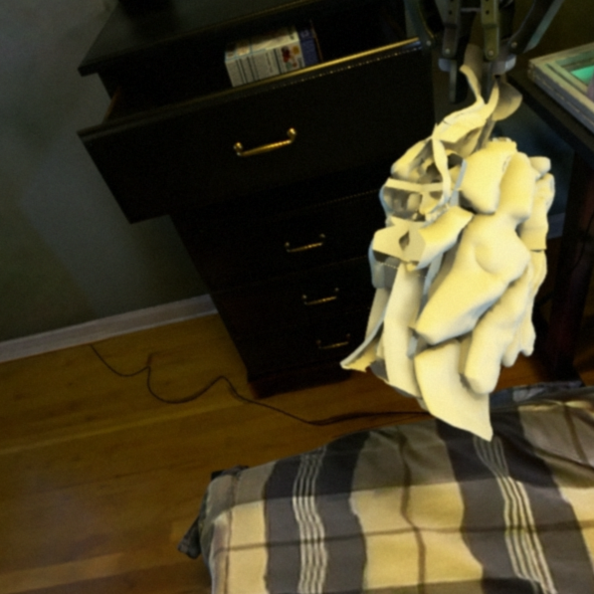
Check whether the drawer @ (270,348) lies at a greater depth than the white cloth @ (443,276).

yep

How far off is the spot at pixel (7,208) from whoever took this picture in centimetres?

177.5 centimetres

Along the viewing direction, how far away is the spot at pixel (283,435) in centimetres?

168.3 centimetres

